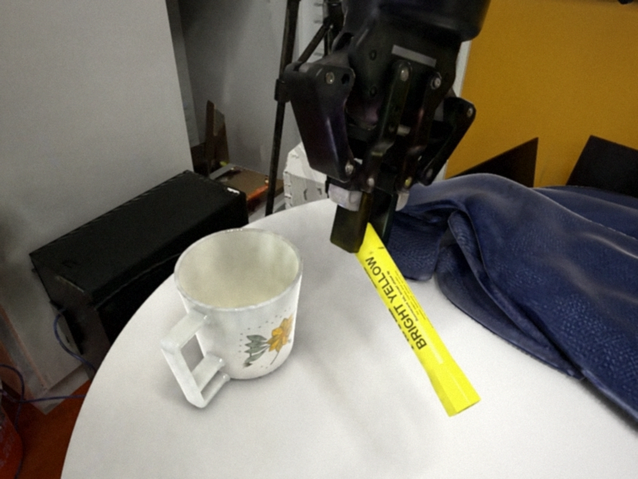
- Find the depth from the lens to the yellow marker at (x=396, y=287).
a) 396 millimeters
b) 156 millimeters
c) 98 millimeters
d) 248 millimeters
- d
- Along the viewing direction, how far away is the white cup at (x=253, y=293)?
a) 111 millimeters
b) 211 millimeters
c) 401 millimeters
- c
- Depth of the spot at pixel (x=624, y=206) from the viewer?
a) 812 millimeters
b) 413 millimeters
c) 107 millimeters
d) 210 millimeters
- a
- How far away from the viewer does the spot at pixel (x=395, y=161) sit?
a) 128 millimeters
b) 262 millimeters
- b
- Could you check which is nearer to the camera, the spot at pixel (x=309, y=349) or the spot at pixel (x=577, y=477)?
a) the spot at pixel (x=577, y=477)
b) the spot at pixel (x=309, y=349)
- a
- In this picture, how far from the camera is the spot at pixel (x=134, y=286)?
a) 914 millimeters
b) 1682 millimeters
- a
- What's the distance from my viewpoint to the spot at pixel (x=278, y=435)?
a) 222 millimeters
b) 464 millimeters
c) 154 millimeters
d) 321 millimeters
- d
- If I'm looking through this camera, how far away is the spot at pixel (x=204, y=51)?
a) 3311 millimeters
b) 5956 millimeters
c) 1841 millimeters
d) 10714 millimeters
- c
